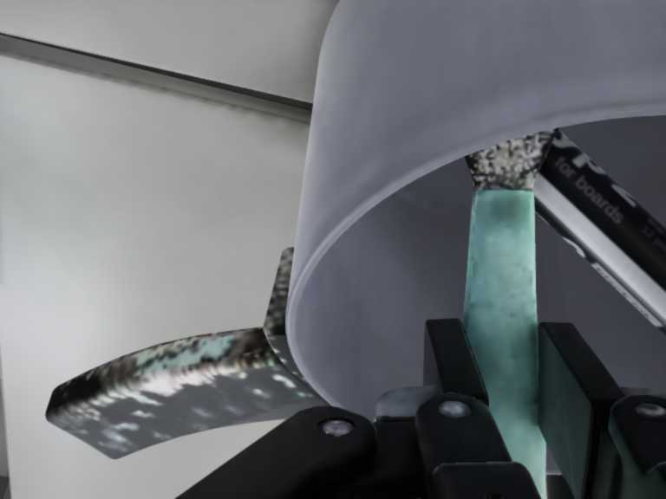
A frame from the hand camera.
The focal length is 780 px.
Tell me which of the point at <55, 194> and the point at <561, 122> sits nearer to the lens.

point at <561, 122>

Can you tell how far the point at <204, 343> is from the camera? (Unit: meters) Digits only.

0.191

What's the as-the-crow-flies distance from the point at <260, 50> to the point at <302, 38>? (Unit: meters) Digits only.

0.012

